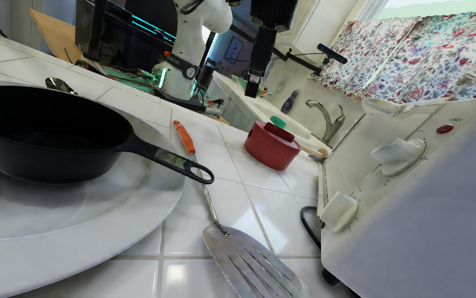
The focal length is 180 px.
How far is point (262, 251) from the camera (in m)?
0.161
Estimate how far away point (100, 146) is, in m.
0.180
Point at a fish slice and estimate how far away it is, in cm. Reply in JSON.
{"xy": [216, 234], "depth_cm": 15.8}
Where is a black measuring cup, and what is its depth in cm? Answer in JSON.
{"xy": [70, 148], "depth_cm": 16.2}
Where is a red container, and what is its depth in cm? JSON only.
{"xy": [260, 139], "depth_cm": 37.2}
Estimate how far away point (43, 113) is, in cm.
15.6
